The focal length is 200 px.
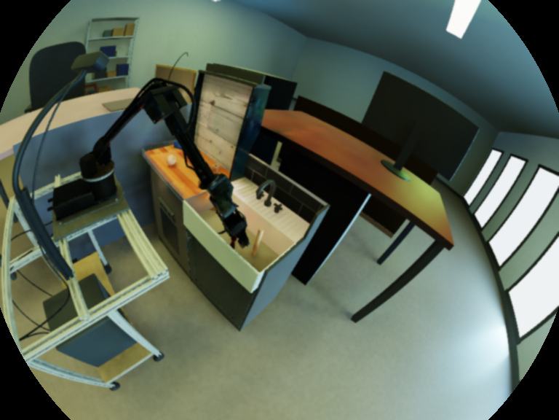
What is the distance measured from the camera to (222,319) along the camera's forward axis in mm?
837

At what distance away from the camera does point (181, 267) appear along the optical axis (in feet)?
3.14

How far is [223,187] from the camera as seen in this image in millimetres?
409

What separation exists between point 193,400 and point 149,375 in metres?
0.20

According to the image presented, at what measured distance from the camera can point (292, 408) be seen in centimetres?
57.3

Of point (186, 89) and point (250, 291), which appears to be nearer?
point (186, 89)

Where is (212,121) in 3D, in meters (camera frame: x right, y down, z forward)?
(-0.278, -0.365, 0.756)

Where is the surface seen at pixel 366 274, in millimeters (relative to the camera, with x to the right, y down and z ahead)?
(625, 463, 1325)

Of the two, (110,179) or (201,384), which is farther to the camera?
(201,384)

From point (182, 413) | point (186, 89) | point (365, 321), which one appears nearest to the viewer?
point (186, 89)

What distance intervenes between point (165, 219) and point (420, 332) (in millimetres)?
1719

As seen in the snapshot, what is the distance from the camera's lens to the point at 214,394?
553mm

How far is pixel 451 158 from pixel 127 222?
134.6cm

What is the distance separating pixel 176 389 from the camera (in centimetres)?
51.4

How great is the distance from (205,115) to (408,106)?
100.0 cm

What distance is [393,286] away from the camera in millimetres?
783

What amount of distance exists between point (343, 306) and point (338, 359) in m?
0.34

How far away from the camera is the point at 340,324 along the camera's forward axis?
975 mm

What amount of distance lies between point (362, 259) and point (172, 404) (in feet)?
4.88

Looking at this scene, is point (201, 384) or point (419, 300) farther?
point (419, 300)

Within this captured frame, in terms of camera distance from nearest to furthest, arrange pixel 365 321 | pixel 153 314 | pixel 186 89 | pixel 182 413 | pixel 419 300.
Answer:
pixel 186 89
pixel 182 413
pixel 153 314
pixel 365 321
pixel 419 300

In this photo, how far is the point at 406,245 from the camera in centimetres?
177.6

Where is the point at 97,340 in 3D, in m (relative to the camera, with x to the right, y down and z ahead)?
(-0.497, 0.358, 0.314)
